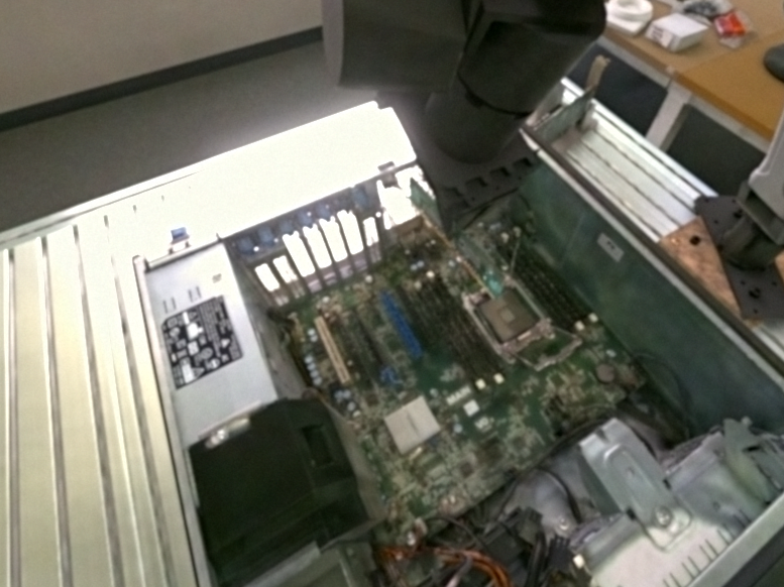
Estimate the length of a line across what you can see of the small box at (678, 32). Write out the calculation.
Physical span ≈ 12.1 cm
Endpoints: (654, 21), (697, 42)
Span in the image = √((697 - 654)² + (42 - 21)²) = 48 px
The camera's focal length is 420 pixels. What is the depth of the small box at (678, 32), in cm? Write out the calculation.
Distance from the camera = focal length · physical span / span in the image = 420 · 12.1 / 48 = 105.9 cm
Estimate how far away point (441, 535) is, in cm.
38.3
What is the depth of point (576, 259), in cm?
48.3
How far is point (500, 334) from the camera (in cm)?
48.5
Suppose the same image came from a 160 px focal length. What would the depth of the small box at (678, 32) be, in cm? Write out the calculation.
Distance from the camera = focal length · physical span / span in the image = 160 · 12.1 / 48 = 40.3 cm
